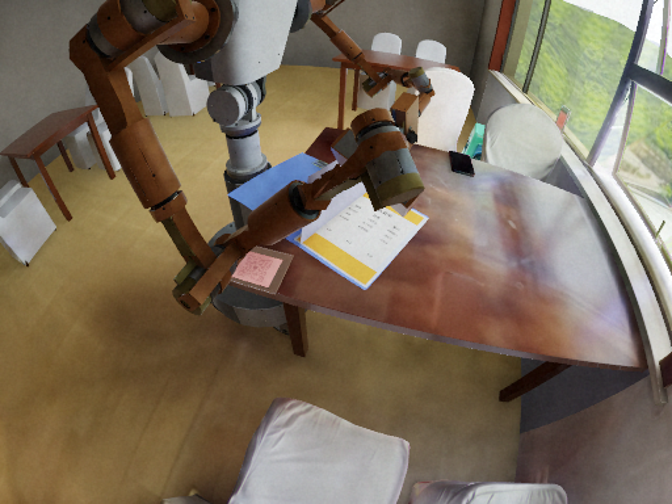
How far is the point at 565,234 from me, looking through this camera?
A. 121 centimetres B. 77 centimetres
B. 77 centimetres
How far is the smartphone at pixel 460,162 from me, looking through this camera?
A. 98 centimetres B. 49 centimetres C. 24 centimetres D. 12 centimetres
A. 98 centimetres
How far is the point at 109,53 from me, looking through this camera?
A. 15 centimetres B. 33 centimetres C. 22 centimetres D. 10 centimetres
C. 22 centimetres
